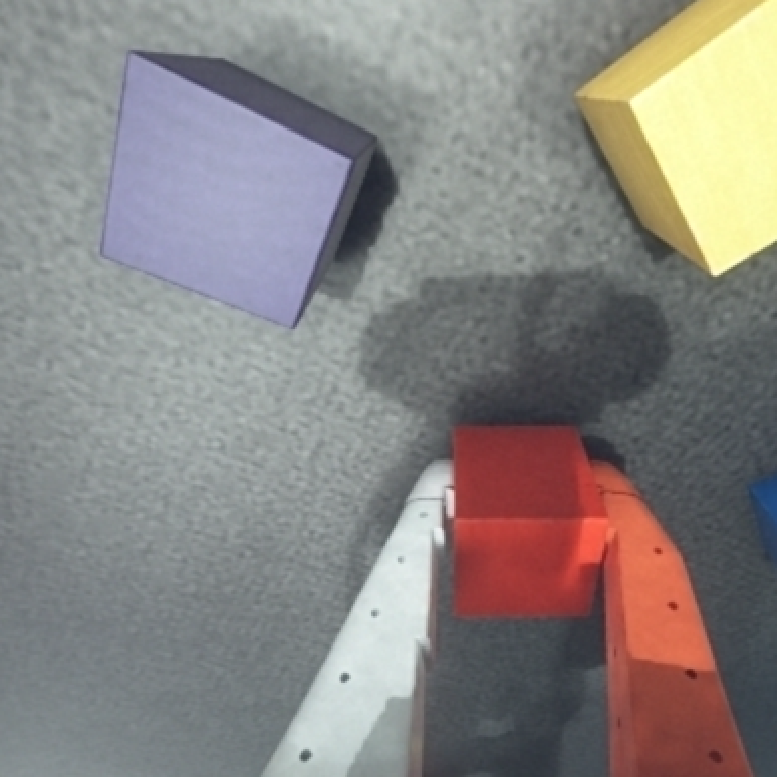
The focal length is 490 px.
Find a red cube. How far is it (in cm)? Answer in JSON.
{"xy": [535, 537], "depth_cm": 9.4}
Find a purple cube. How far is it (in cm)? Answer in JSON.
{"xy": [255, 163], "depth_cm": 6.4}
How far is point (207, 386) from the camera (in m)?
0.116
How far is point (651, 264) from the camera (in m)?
0.104
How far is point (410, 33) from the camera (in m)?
0.082
